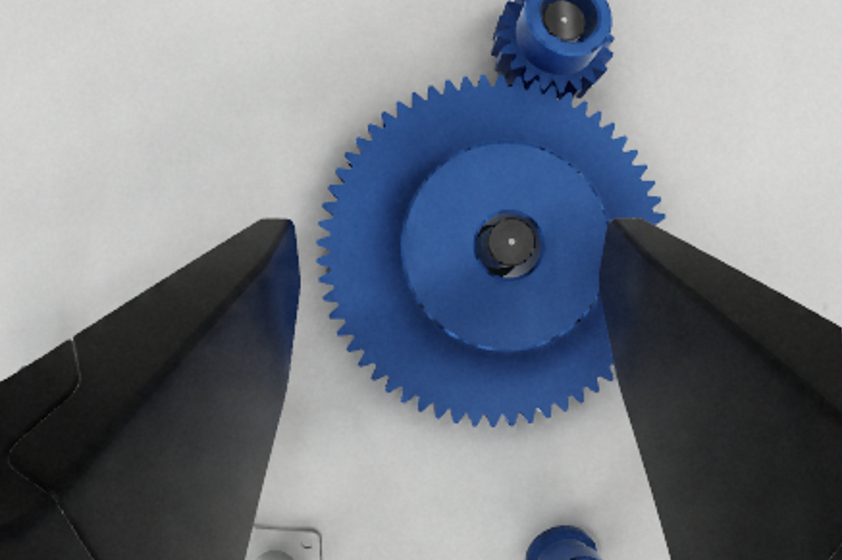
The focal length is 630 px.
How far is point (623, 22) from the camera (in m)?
0.12
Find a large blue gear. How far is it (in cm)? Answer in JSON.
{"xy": [421, 276], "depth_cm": 9.7}
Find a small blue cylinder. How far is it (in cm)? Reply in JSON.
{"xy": [561, 557], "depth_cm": 9.7}
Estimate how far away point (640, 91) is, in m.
0.12
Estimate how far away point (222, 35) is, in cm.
12.3
